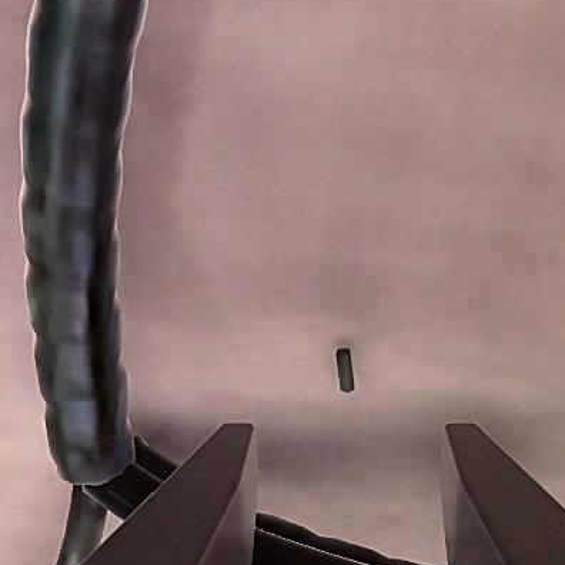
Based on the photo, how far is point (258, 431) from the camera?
0.129 m

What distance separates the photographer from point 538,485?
8.2 cm

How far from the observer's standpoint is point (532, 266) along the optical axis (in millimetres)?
111

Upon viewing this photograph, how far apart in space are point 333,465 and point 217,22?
0.241 feet

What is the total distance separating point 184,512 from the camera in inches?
3.15

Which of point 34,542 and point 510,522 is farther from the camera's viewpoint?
point 34,542

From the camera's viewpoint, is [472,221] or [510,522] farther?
[472,221]

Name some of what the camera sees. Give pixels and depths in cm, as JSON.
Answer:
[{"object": "black wire harness", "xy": [74, 217], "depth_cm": 9.8}]

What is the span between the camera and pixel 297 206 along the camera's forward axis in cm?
11.0

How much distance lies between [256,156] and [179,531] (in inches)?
2.02

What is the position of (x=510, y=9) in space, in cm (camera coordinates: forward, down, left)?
(9.5, -3.4, -2.8)

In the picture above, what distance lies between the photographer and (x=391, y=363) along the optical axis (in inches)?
4.75

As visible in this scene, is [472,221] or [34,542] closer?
[472,221]

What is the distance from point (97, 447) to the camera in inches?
4.53

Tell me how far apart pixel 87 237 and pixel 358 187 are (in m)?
0.037

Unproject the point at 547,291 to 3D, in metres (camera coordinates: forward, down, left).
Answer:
(0.113, 0.001, -0.039)

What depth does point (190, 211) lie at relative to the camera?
0.112 metres

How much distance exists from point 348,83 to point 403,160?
0.013 m
